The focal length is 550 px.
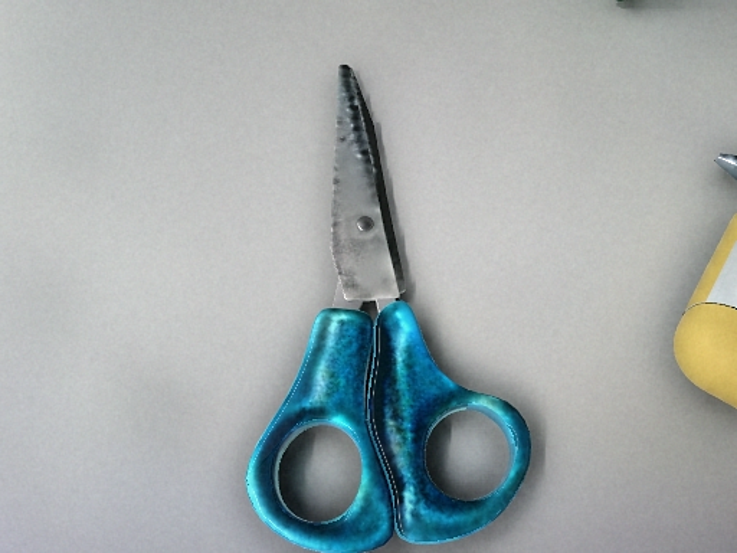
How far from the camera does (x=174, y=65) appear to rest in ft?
0.58

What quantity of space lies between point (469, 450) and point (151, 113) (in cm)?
13.6

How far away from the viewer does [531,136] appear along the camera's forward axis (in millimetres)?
159

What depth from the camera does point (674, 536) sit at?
116 millimetres

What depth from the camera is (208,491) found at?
125 mm

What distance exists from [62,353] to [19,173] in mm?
61

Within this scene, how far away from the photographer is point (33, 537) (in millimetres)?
123

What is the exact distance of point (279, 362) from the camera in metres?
0.14

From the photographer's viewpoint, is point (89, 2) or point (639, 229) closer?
point (639, 229)

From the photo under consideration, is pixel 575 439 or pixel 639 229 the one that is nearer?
pixel 575 439

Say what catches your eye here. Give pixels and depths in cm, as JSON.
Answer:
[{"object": "blue scissors", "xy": [357, 219], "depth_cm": 14.5}]

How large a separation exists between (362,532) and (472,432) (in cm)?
3.4

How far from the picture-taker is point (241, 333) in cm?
14.0

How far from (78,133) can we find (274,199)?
6.8cm

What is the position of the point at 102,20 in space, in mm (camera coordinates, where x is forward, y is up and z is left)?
(188, 87, 91)

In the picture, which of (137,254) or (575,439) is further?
(137,254)

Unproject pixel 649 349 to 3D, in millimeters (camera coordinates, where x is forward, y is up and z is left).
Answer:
(132, -18, -68)

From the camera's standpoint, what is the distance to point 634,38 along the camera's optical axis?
6.75 inches
